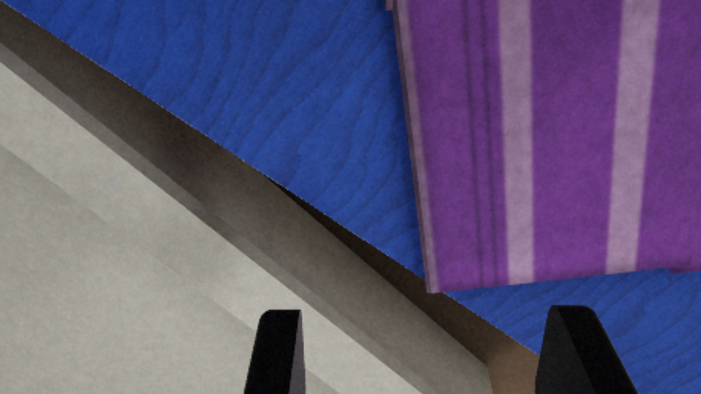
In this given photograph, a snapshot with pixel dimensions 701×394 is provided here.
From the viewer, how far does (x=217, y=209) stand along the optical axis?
0.751 ft

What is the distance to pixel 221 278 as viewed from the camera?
203 millimetres

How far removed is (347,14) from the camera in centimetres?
13.7

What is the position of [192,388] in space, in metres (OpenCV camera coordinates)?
(-0.085, 0.104, 0.336)

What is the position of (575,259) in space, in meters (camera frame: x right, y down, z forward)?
(0.059, 0.017, 0.162)

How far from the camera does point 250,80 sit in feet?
0.48

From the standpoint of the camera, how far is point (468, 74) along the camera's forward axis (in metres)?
0.14

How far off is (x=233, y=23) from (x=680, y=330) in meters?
0.15

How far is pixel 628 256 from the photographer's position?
16.1cm

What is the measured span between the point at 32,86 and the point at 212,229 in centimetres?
6.4

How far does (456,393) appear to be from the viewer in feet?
0.92

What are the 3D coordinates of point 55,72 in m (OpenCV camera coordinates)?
(-0.098, -0.041, 0.208)

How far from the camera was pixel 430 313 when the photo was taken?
311 millimetres

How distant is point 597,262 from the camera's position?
162mm
